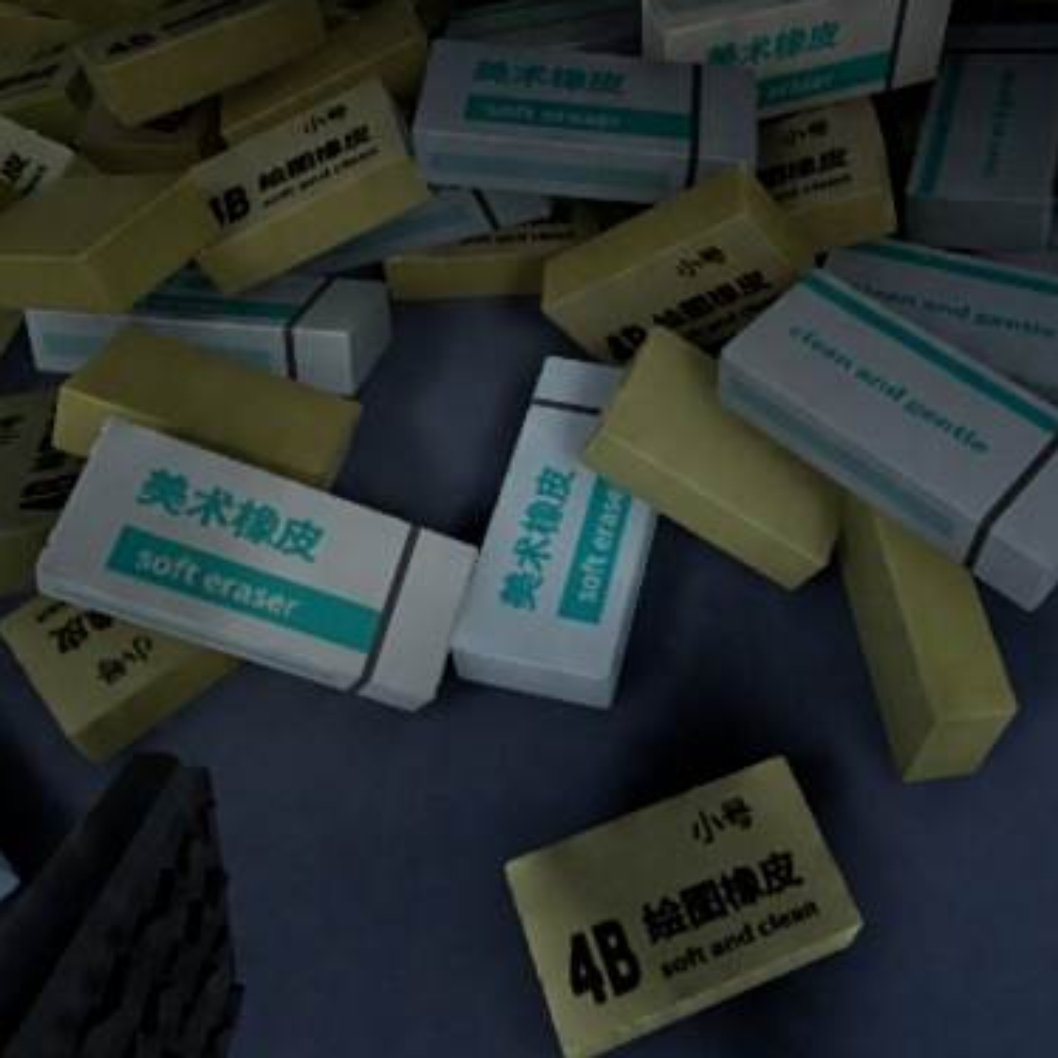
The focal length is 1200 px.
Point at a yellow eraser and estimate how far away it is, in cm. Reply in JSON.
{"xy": [626, 895], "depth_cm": 14.0}
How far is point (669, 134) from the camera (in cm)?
17.7
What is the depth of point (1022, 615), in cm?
17.3
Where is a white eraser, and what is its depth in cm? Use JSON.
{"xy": [346, 598], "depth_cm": 15.5}
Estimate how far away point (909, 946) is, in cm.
14.7
